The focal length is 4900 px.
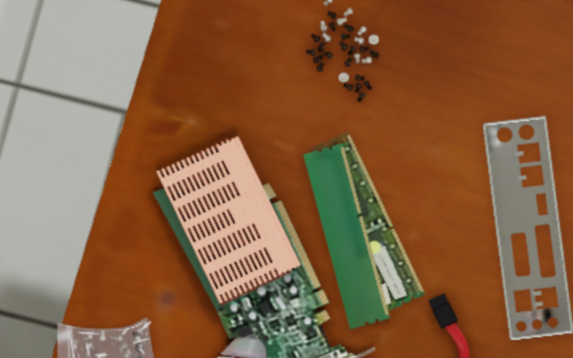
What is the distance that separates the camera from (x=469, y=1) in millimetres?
3590

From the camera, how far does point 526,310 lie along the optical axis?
354.4 cm

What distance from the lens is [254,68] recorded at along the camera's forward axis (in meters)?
3.585

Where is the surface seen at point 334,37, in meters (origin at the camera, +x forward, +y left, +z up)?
(3.588, -0.035, 0.104)

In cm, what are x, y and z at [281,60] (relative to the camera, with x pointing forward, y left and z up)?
(358.5, 0.3, 8.7)

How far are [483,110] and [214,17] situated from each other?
20.9 cm

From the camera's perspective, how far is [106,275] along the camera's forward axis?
3557mm

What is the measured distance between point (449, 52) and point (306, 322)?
22.8 centimetres

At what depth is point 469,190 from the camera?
3.563 metres

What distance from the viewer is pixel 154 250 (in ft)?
11.679

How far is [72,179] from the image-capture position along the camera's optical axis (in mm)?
4339

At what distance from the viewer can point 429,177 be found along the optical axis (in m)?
3.565

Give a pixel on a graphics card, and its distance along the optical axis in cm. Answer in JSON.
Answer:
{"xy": [232, 236], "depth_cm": 353.3}

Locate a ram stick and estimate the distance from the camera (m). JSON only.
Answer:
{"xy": [327, 186], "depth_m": 3.561}

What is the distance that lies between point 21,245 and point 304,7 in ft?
2.616
